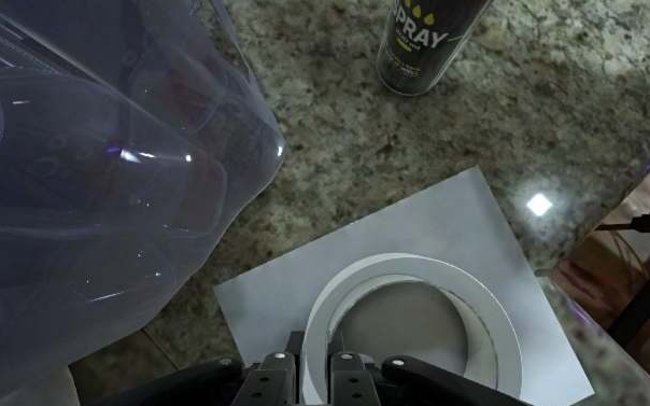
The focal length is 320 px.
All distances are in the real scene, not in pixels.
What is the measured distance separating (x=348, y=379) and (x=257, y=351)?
0.096 meters

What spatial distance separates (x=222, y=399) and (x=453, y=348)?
4.80 inches

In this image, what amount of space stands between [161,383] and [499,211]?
6.88 inches

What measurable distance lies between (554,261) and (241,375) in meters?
0.239

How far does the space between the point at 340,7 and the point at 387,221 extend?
0.619ft

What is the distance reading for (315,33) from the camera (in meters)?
0.260

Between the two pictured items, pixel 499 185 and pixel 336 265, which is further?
pixel 499 185

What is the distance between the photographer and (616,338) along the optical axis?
37.50 inches

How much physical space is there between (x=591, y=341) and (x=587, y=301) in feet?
3.574

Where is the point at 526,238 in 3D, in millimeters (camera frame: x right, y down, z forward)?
(152, 27, 242)

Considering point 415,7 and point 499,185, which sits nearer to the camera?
point 415,7

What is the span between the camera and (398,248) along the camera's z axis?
0.177m

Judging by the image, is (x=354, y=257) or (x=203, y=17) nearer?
(x=354, y=257)

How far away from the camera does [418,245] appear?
0.582 feet

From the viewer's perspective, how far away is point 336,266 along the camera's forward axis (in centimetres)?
17.7

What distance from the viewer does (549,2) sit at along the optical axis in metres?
0.260

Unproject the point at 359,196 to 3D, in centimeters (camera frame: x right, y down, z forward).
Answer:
(2.7, -0.5, 24.7)

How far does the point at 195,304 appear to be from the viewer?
0.240 metres

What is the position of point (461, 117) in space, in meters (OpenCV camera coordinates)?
(0.106, -0.066, 0.252)

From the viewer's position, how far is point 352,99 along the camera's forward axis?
10.01 inches

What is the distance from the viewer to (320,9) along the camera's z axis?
0.262 metres
